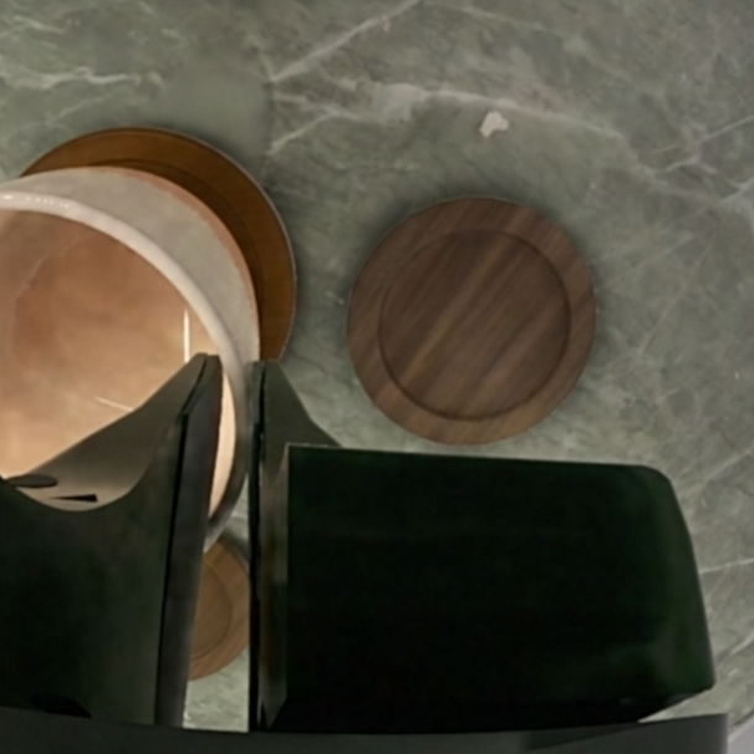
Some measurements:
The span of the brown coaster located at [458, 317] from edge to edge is 3.5 in.
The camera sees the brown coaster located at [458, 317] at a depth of 9.9 in.
